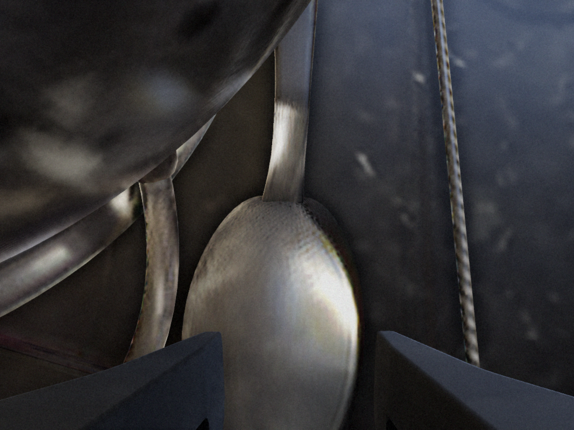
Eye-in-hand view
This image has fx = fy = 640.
1. Could you estimate how far the surface at <69, 188> is from the camera in centimetres? No need to be exact.
Roughly 7cm
2. I want the one farther from the camera, the surface at <361, 343> or the surface at <134, 108>.
The surface at <361, 343>
3. how far is the thin twisted-wire utensil located at <456, 193> from the surface at <361, 343> in real life
(in centimetres) No need to be exact.
Roughly 4cm
4. From where this photo was taken, how far away is the thin twisted-wire utensil located at <456, 193> in centimetres? No need to be exact.
Roughly 14cm
5. Where along the depth axis is the surface at <320, 207>, counting from the camera in centimetres? No need to be exact.
Roughly 14cm
6. How far is the surface at <330, 328> from where the picture was taken in centimetres? No need to be exact.
Roughly 13cm
